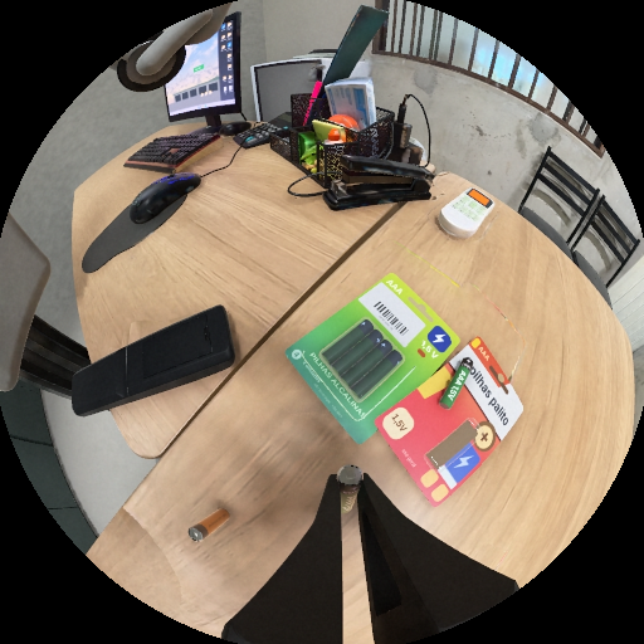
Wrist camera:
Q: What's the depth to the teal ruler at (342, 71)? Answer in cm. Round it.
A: 17 cm
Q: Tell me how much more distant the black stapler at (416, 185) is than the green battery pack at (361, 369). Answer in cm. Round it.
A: 9 cm
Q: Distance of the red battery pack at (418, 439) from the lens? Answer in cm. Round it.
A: 14 cm
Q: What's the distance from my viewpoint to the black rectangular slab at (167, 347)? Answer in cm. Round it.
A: 15 cm
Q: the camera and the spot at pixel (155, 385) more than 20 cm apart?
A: no
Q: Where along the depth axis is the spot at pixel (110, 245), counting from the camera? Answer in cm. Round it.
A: 24 cm
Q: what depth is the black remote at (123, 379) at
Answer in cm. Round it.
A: 14 cm
